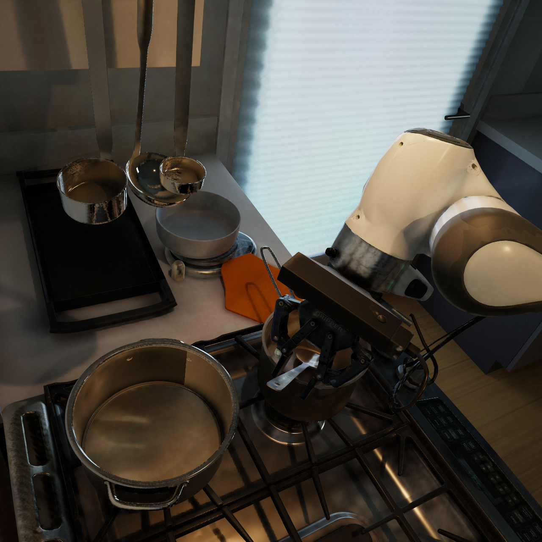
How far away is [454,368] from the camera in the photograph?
220.1 cm

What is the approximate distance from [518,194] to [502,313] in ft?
5.304

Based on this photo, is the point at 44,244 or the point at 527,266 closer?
the point at 527,266

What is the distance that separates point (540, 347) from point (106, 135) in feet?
6.661

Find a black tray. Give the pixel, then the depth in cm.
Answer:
(107, 255), 104.0 cm

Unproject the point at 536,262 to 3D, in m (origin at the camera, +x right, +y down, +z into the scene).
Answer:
(0.228, -0.007, 0.434)

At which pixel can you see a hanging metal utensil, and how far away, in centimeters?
[89,186], 58.4 centimeters

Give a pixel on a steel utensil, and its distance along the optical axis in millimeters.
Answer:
[311,362], 867 millimeters

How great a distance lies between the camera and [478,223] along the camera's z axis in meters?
0.444

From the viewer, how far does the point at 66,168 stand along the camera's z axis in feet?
1.808

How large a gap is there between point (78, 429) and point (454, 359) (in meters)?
1.898

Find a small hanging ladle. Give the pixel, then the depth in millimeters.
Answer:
[180,182], 589 millimeters

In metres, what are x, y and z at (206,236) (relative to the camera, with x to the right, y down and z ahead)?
(-0.137, -0.075, 1.084)

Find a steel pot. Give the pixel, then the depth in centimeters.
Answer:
[147,446], 71.9 centimeters

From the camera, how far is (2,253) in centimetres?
102.1

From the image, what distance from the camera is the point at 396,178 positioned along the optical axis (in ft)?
1.689

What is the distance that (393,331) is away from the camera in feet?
1.633

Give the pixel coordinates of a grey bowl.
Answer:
[201,227]

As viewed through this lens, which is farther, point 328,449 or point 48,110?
point 48,110

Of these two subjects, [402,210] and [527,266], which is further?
[402,210]

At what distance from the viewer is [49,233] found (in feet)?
3.484

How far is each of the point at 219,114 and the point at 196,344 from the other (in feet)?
2.497

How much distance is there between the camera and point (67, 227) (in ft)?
3.559
